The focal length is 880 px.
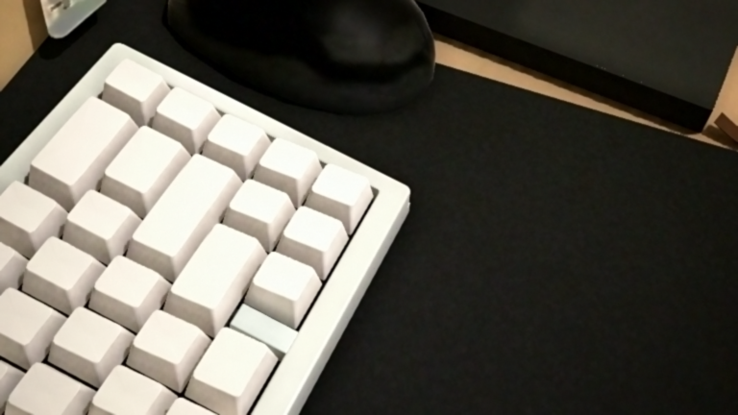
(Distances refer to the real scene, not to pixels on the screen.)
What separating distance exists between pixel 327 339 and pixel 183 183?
0.066 meters

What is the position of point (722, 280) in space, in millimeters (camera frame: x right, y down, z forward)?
(121, 25, 301)

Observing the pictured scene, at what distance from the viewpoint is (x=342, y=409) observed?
26.7cm

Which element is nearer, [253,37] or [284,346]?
[284,346]

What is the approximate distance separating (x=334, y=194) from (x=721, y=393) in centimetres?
13.7

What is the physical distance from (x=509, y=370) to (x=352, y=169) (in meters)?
0.083

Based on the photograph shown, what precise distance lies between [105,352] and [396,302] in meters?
0.096

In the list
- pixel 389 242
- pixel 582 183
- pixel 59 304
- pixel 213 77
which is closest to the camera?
pixel 59 304

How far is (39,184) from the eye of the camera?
0.268 meters

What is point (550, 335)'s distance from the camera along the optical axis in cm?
28.5

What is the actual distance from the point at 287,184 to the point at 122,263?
58mm

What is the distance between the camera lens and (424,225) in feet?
1.012

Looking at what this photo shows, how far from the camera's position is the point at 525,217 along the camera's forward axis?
12.30 inches

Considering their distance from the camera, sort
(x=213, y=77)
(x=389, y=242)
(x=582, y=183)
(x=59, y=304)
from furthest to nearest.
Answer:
(x=213, y=77) > (x=582, y=183) > (x=389, y=242) > (x=59, y=304)

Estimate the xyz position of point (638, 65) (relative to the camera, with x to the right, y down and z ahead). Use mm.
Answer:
(106, -56, 345)

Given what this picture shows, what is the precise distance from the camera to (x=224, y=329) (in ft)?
0.819

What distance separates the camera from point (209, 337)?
0.859 feet

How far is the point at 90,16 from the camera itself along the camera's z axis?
363mm

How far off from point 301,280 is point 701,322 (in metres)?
0.135

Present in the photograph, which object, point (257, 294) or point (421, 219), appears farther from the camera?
point (421, 219)

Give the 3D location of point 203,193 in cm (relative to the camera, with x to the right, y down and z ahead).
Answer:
(-5.1, -0.4, 27.2)

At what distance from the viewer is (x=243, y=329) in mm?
257

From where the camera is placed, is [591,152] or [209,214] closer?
[209,214]
